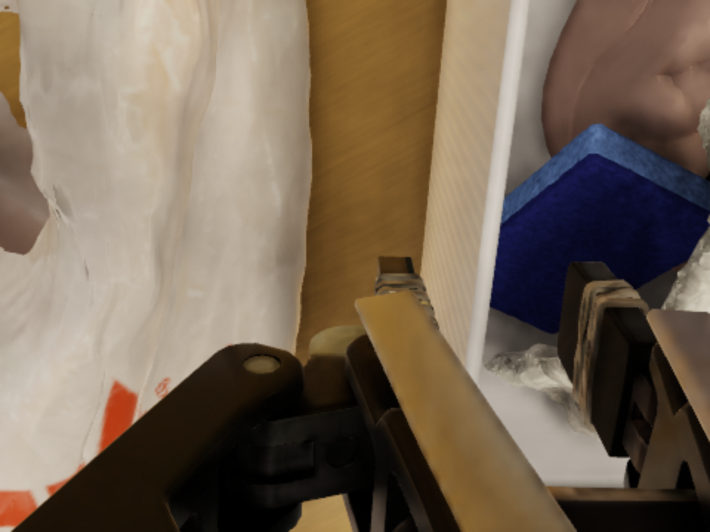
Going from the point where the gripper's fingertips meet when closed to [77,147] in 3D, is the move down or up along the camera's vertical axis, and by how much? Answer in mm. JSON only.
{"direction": "up", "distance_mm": 41}

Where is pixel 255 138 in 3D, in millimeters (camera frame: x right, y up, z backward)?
(-40, 51, -330)

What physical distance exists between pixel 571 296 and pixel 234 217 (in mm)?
191

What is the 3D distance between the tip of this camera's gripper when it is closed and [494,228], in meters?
0.045

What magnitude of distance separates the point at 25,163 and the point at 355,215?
5.69 inches

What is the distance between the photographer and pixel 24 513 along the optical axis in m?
0.280

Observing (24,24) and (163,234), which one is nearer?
(24,24)

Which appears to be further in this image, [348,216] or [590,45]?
[348,216]

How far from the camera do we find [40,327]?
0.253 metres

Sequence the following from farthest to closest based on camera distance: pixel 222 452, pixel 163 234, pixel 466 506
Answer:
1. pixel 163 234
2. pixel 222 452
3. pixel 466 506

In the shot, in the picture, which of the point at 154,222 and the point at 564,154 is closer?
the point at 154,222

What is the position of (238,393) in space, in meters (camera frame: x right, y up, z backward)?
(-0.016, -0.017, -0.112)

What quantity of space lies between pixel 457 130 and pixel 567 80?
0.072 m

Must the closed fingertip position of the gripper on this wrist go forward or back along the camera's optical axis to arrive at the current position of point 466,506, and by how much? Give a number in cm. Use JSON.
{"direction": "back", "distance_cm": 8.9}

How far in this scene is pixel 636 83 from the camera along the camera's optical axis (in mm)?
294

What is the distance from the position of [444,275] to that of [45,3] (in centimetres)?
15.8

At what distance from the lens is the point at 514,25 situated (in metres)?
0.194

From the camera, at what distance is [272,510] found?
12.4cm

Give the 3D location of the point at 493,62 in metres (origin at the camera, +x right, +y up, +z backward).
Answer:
(0.037, 0.055, -0.225)

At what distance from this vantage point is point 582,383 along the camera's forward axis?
15.6cm

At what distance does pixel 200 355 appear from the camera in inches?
13.46

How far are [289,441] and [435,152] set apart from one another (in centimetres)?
24.8

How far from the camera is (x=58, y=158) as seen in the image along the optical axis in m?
0.239

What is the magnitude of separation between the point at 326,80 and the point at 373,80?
20 millimetres

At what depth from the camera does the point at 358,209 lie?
377 millimetres

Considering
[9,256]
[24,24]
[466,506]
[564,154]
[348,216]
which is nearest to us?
[466,506]

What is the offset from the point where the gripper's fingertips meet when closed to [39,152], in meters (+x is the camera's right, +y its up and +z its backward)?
(-0.117, 0.039, -0.066)
